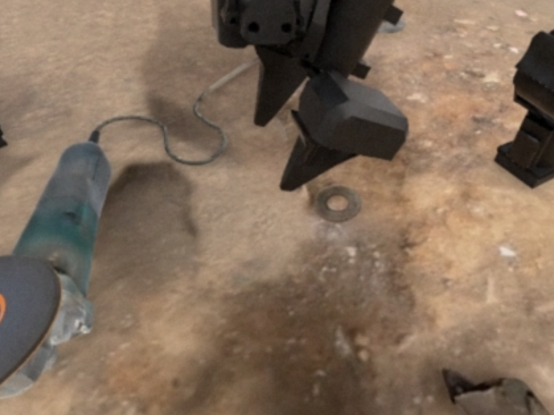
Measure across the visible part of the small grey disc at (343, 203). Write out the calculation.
True span ≈ 5.4 cm
Edges: (315, 203), (360, 203)
Span in the image = 360 − 315 = 45 px
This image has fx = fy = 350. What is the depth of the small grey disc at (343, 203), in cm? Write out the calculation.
Depth = focal length × true span ÷ span in the image = 350 × 5.4 ÷ 45 = 42.0 cm
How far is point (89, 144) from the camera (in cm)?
43.2
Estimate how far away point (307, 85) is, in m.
0.205
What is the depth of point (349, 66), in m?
0.243
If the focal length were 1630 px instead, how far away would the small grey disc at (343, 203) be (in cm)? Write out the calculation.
Depth = focal length × true span ÷ span in the image = 1630 × 5.4 ÷ 45 = 195.6 cm
